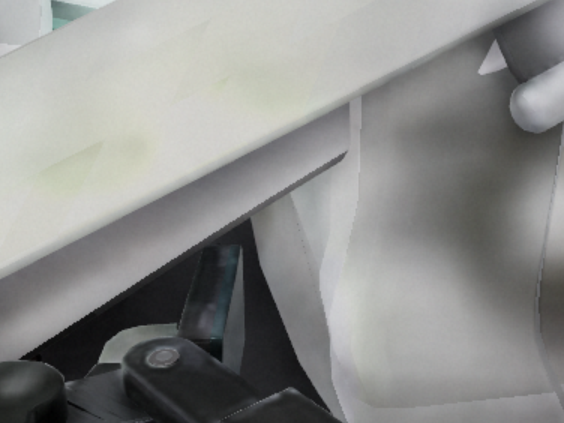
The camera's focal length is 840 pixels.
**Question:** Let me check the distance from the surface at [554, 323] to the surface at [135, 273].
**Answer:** Around 7.0 cm.

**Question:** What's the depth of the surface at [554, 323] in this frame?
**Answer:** Around 13.5 cm.

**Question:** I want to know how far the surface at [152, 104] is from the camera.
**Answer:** Around 12.9 cm.

